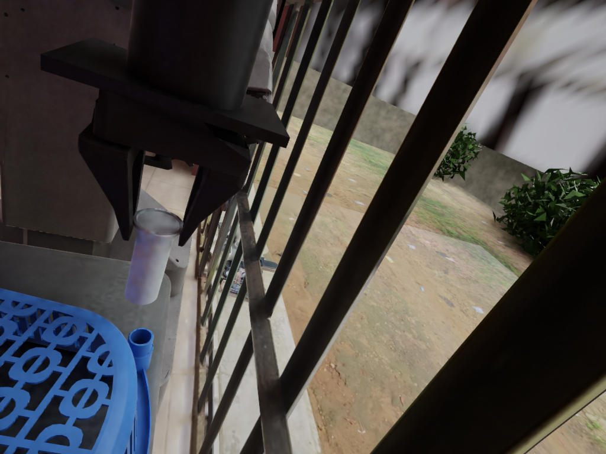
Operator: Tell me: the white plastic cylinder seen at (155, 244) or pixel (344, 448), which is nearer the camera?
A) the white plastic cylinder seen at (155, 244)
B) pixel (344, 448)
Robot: A) the white plastic cylinder seen at (155, 244)
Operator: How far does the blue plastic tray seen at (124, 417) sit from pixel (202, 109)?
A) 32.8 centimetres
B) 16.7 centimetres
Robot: B) 16.7 centimetres
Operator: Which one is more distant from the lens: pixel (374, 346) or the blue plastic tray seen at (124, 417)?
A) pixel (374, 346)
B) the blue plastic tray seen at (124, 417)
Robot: A) pixel (374, 346)
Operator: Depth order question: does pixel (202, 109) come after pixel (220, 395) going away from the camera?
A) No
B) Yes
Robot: A) No
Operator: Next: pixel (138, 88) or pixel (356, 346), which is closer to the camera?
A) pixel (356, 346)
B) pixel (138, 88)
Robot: B) pixel (138, 88)
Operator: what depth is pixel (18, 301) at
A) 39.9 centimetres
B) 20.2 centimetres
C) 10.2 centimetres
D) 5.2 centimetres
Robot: B) 20.2 centimetres
